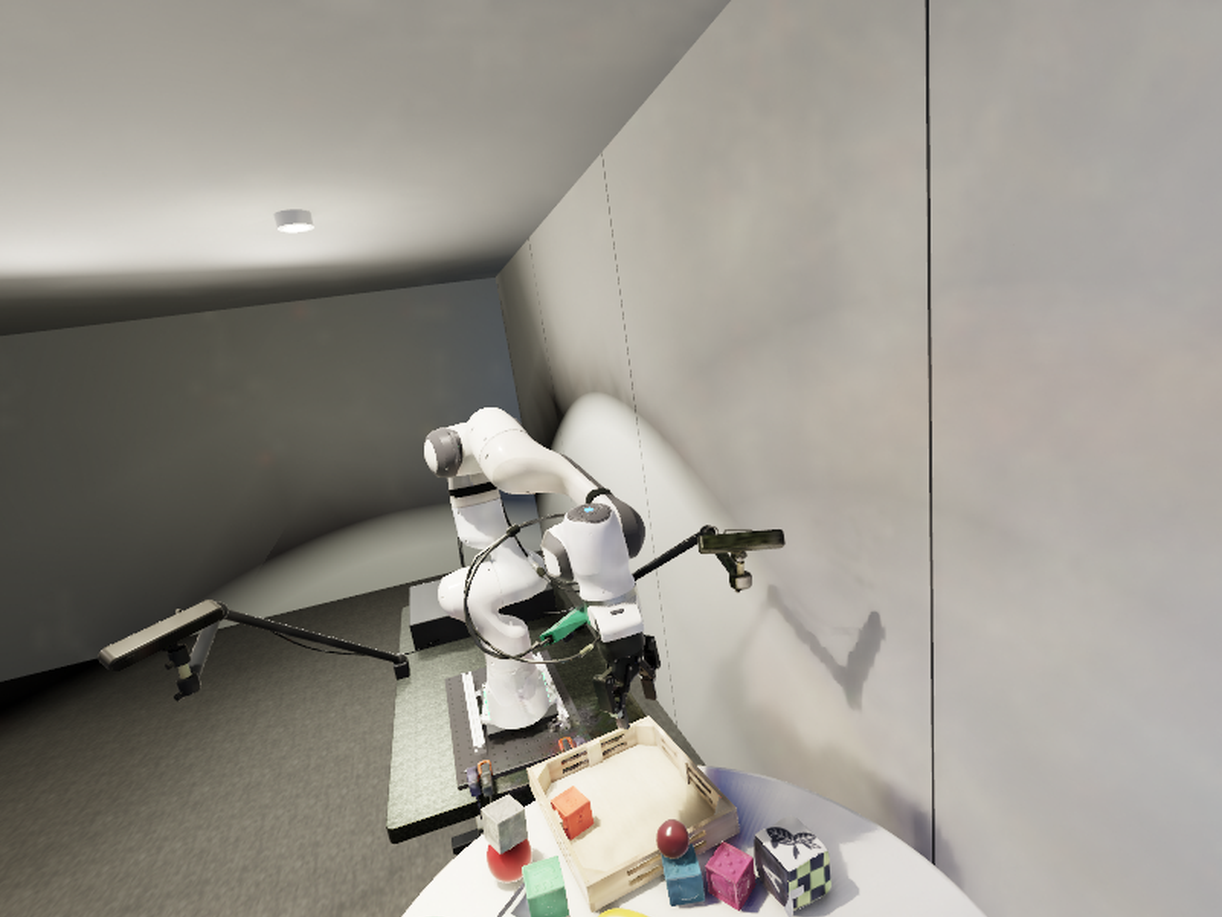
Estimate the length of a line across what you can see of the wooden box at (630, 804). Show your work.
Actual size: about 28.4 cm
Edge pixels: (557, 841), (700, 770)
Apparent size = sqrt((700 - 557)^2 + (841 - 770)^2) = 160 px
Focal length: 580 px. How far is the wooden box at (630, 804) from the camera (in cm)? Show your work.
Distance = focal length * actual size / apparent size = 580 * 28.4 / 160 = 103.0 cm
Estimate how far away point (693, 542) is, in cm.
154.1
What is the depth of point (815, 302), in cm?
128.9
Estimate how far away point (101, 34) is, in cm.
112.4
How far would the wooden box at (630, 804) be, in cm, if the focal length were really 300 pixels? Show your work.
Distance = focal length * actual size / apparent size = 300 * 28.4 / 160 = 53.2 cm
